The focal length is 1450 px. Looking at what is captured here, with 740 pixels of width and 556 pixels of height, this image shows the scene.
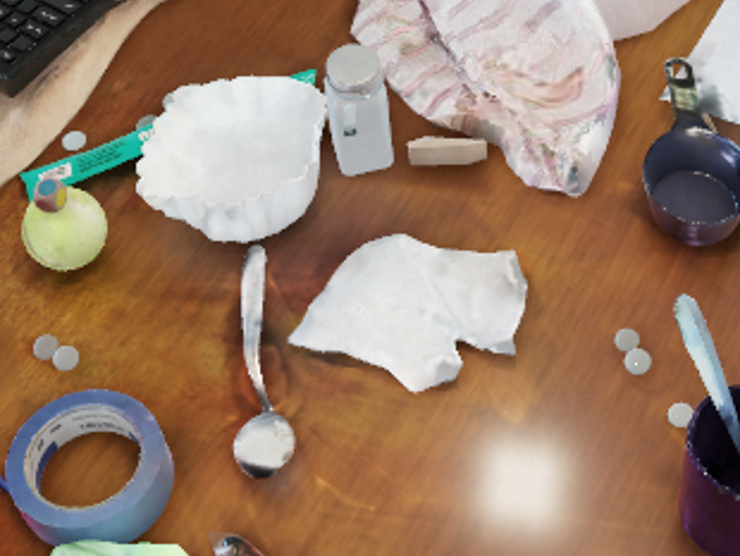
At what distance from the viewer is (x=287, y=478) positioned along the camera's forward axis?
1.022m

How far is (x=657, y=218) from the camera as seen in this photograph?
43.58 inches

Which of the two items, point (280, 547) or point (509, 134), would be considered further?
point (509, 134)

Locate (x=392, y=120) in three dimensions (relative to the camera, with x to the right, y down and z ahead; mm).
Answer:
(19, -131, 1202)

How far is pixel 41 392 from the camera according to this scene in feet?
3.530

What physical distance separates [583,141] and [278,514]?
38.2 centimetres

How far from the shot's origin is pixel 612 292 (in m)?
1.090

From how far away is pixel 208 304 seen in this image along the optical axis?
1.110 metres

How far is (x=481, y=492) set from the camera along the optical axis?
3.297 ft

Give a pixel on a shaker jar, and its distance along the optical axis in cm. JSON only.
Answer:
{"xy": [359, 120], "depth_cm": 111.5}

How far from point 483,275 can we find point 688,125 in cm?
20.4

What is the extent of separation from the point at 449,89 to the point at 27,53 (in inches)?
14.08

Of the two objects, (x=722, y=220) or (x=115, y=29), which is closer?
(x=722, y=220)

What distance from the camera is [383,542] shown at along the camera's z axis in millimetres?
989

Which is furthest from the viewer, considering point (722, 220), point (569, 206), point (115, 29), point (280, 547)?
point (115, 29)

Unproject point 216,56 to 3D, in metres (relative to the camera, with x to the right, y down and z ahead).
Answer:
(-0.135, -0.194, 1.258)

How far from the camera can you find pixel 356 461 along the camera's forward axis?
1025mm

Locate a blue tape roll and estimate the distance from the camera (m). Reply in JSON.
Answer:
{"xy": [144, 499], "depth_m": 0.986}

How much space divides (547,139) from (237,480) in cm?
36.7
